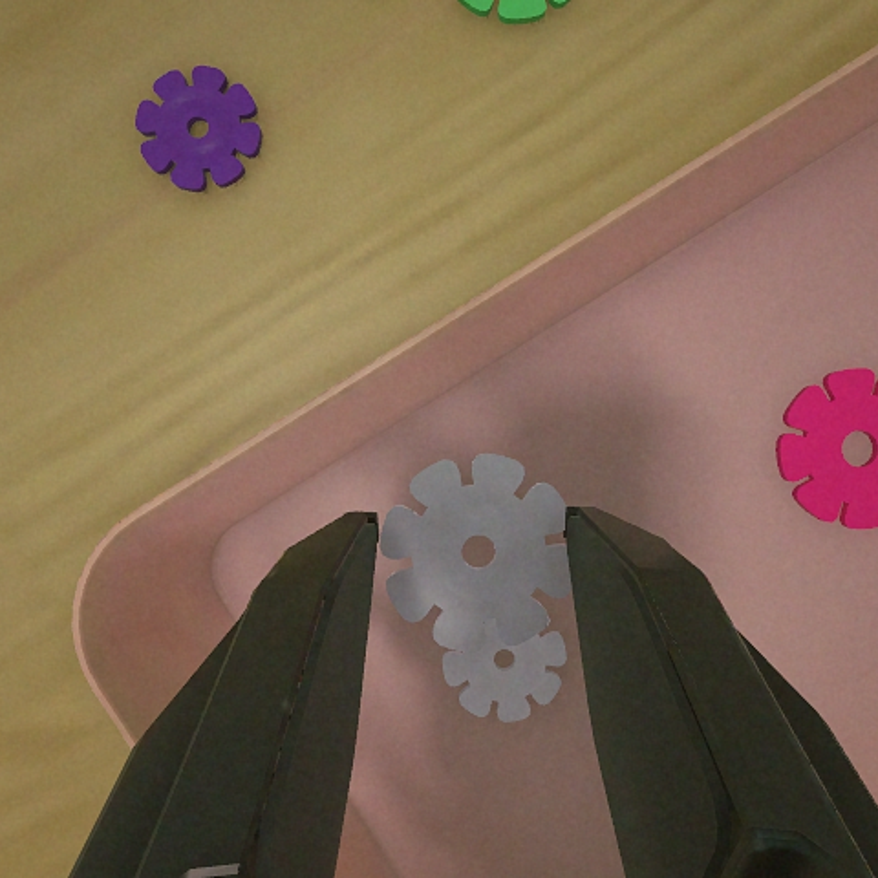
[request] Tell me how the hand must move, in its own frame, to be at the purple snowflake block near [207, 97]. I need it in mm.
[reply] Left by 69 mm, up by 62 mm, forward by 96 mm.
